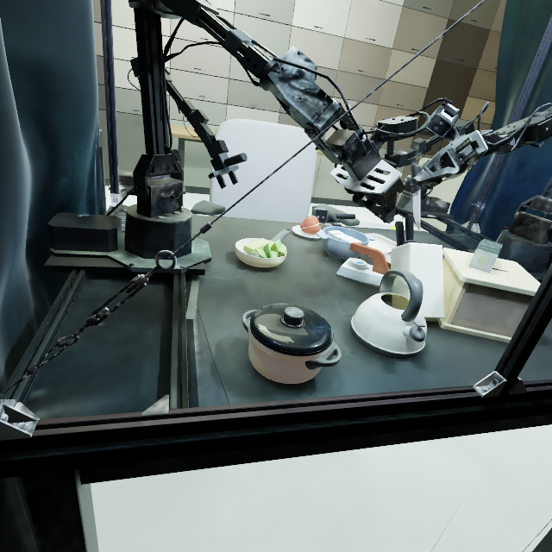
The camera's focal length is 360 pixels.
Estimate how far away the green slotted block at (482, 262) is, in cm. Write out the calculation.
True span ≈ 3.9 cm
Endpoints: (480, 270), (487, 249)
Apparent span = √((487 - 480)² + (270 - 249)²) = 22 px
Distance from the camera = focal length × true span / apparent span = 360 × 3.9 / 22 = 63.8 cm
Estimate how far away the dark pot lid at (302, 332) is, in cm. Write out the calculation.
True span ≈ 11.3 cm
Endpoints: (250, 319), (332, 340)
Apparent span = √((332 - 250)² + (340 - 319)²) = 85 px
Distance from the camera = focal length × true span / apparent span = 360 × 11.3 / 85 = 47.9 cm
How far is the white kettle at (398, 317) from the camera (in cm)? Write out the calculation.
True span ≈ 12.6 cm
Endpoints: (372, 351), (423, 287)
Apparent span = √((423 - 372)² + (351 - 287)²) = 82 px
Distance from the camera = focal length × true span / apparent span = 360 × 12.6 / 82 = 55.3 cm
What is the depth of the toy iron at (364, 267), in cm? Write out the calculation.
True span ≈ 8.3 cm
Endpoints: (359, 283), (371, 247)
Apparent span = √((371 - 359)² + (283 - 247)²) = 38 px
Distance from the camera = focal length × true span / apparent span = 360 × 8.3 / 38 = 78.6 cm
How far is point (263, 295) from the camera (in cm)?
67.8
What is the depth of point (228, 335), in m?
0.55
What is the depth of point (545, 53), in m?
1.05
